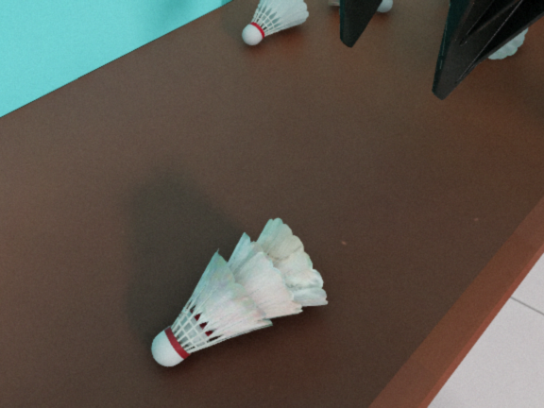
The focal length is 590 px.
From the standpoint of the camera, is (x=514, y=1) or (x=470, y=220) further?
(x=470, y=220)

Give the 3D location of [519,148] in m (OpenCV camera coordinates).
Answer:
(0.217, -0.048, 0.531)

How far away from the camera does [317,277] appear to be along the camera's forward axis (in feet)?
1.208

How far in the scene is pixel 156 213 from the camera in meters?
0.487

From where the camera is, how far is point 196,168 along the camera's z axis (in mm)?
530

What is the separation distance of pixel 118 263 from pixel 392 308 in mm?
205

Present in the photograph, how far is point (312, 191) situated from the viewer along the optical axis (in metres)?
0.500

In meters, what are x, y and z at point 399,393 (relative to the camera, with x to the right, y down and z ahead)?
(0.076, 0.114, 0.362)

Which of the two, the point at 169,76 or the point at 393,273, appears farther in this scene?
the point at 169,76

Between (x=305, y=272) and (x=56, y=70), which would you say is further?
(x=56, y=70)

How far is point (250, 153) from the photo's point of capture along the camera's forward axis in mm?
543

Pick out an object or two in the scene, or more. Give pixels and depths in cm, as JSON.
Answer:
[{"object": "white feather shuttlecock", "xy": [287, 18], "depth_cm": 69.6}]

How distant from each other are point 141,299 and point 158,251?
0.156 ft

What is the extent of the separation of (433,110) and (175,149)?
0.826 feet

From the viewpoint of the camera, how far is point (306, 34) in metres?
0.715

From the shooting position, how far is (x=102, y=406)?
14.10 inches

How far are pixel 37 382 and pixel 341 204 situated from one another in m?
0.263

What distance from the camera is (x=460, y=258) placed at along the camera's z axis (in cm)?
43.8
